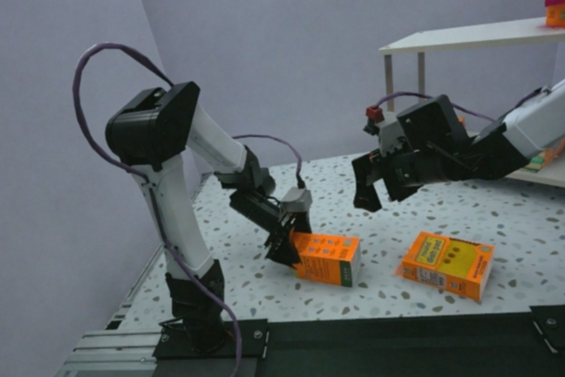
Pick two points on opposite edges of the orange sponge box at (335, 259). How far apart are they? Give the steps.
True span ≈ 12.5 cm
Edge pixels: (299, 255), (360, 263)
Apparent span = √((360 - 299)² + (263 - 255)²) = 62 px
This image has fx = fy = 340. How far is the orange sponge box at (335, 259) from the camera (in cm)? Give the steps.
Distance from the camera = focal length × true span / apparent span = 340 × 12.5 / 62 = 68.5 cm
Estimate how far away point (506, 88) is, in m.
1.066
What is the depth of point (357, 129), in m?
1.193
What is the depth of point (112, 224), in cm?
83.7
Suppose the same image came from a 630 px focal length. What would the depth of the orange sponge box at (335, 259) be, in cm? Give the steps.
Distance from the camera = focal length × true span / apparent span = 630 × 12.5 / 62 = 127.0 cm
